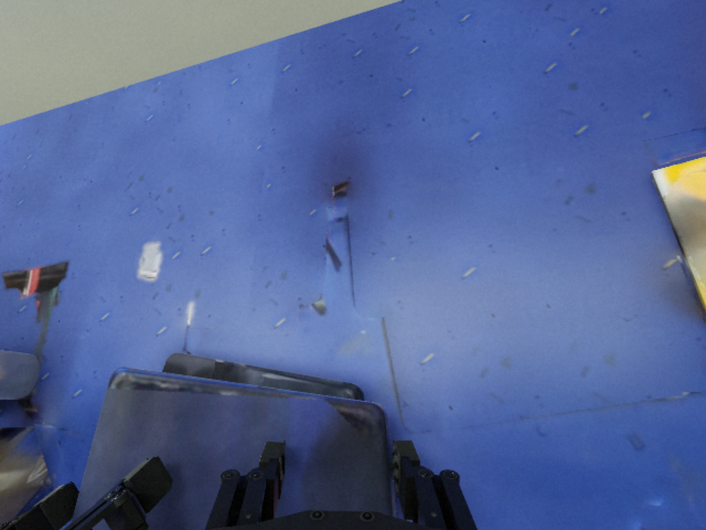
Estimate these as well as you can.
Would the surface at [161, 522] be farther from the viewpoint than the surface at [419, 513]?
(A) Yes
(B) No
A
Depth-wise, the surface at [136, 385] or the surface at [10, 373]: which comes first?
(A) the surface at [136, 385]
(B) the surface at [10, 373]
A
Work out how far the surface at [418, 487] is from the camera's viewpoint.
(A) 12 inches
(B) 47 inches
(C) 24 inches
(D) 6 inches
D
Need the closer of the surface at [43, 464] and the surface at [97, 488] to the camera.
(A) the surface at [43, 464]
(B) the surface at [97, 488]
B
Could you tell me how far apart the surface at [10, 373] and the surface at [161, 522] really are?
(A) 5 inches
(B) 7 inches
B
